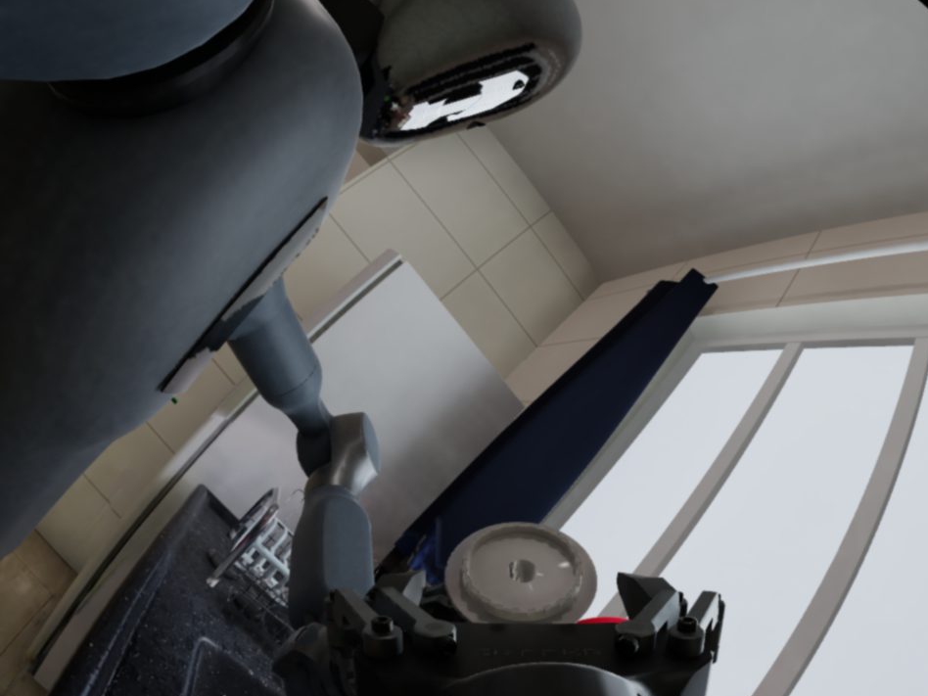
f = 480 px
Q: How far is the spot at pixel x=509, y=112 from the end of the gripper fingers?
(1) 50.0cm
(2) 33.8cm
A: (2) 33.8cm
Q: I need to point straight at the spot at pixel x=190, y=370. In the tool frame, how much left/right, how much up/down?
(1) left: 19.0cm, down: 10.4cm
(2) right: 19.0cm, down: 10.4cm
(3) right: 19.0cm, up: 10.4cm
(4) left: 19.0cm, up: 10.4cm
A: (4) left: 19.0cm, up: 10.4cm
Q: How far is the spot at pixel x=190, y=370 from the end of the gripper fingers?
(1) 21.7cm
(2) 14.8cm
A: (1) 21.7cm
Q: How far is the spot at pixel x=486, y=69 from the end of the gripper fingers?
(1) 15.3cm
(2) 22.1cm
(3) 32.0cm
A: (3) 32.0cm
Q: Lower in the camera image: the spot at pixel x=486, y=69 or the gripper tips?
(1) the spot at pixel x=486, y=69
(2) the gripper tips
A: (2) the gripper tips
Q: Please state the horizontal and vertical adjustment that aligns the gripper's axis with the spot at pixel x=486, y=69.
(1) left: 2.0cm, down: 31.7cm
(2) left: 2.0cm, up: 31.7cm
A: (2) left: 2.0cm, up: 31.7cm
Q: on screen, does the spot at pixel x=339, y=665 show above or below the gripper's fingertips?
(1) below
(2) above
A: (1) below
